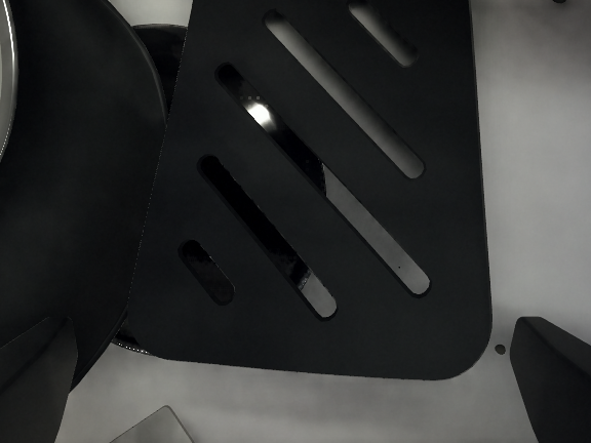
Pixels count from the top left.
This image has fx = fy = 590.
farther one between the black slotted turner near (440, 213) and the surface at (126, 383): The surface at (126, 383).
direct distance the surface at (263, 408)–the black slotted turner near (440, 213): 0.085 m.
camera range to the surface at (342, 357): 0.120 m.
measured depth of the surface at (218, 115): 0.138 m.
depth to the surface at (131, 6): 0.158 m.
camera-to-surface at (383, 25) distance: 0.148 m.
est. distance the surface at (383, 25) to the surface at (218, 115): 0.048 m.
